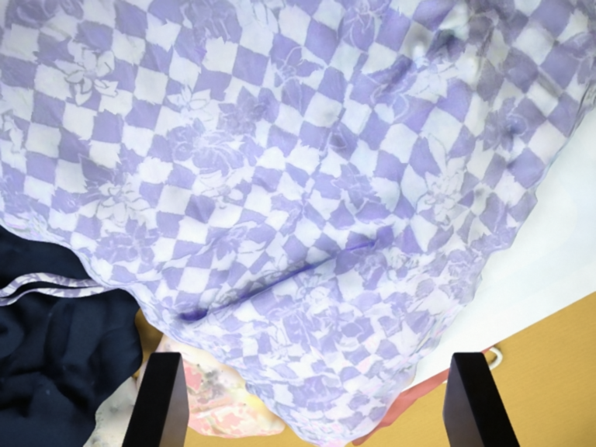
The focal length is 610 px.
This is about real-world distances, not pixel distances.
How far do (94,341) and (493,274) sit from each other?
1.079 feet

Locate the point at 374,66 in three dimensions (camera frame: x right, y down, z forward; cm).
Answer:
(3.3, -6.7, 26.1)

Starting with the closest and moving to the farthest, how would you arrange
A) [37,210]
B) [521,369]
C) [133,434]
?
[133,434] < [37,210] < [521,369]

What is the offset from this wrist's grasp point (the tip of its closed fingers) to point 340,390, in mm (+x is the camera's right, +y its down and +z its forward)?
(20, 63, 207)

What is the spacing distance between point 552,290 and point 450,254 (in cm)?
10.5

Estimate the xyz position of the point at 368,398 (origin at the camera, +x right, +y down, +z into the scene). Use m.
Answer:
(0.044, 0.109, 0.379)

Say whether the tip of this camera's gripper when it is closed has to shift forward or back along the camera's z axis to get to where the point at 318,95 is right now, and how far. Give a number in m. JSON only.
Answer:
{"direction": "forward", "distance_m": 0.136}

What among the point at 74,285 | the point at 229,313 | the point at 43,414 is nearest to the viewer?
the point at 229,313

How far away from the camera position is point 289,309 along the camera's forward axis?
0.338 m

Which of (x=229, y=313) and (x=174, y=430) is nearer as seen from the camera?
(x=174, y=430)

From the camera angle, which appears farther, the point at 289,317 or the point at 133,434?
the point at 289,317

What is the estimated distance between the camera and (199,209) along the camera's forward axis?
33.3cm

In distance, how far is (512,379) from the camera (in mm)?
635

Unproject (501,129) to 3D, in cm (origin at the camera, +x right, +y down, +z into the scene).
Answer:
(9.4, -4.3, 28.2)

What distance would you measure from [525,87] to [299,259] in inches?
5.86

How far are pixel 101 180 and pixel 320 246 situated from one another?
121mm

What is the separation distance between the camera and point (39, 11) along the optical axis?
271mm

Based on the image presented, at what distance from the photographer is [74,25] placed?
27.8cm

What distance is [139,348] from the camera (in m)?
0.565

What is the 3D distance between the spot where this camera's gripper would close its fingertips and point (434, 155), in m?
0.143

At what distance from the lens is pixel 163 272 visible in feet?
1.152

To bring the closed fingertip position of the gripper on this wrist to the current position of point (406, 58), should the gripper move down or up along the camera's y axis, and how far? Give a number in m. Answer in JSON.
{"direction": "up", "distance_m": 0.105}

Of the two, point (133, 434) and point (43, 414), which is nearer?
point (133, 434)

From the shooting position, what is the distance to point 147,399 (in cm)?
12.9

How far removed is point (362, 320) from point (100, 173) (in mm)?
156

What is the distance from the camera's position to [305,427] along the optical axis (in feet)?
1.332

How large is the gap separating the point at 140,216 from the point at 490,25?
0.199m
